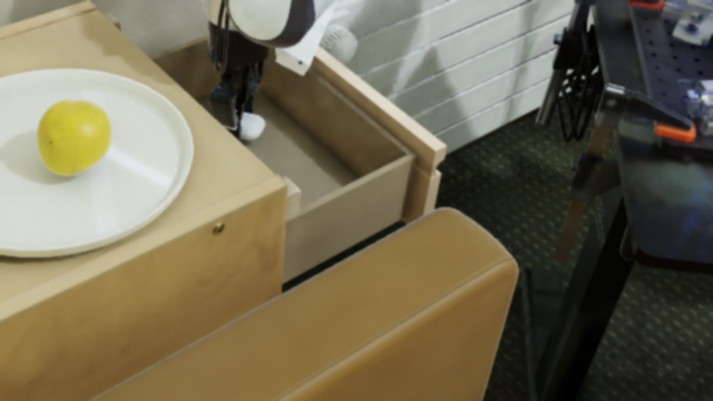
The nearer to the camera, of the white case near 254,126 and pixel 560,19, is the white case near 254,126.
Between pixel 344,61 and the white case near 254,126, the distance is 25cm.
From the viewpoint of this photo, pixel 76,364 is 89cm away.
